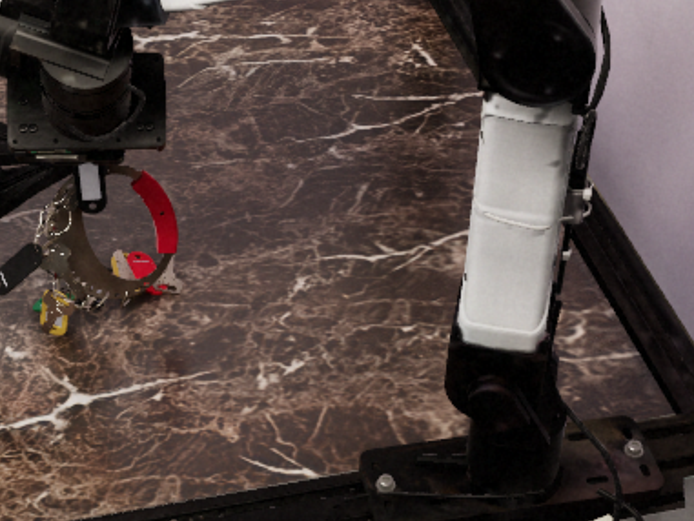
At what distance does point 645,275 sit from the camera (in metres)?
1.523

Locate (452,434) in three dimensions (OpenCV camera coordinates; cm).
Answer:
(7.5, 12.4, 132.4)

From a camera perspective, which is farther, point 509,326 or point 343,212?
point 343,212

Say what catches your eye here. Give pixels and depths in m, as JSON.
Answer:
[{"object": "keyring", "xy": [153, 199], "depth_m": 1.335}]

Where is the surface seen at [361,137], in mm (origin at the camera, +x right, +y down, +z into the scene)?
(13, -106, 1586)

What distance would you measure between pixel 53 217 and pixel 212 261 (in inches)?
7.05

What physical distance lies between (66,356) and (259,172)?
0.266 meters

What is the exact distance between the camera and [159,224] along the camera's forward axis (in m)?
1.353

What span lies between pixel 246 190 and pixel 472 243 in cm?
43.7

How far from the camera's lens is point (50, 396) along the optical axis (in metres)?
1.334

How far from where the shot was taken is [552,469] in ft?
4.066

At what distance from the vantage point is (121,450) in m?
1.297

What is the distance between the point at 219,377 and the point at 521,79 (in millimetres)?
440

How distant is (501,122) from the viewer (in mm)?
1048

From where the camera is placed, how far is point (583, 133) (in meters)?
1.036

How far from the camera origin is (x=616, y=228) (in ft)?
5.143
